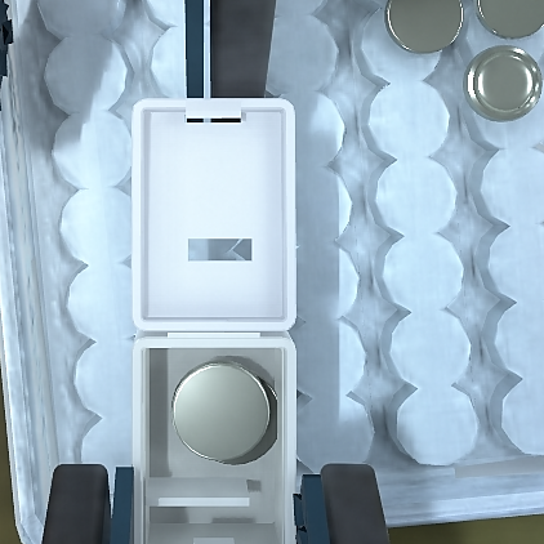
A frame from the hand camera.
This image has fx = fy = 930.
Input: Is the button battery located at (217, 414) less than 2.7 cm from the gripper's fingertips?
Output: Yes
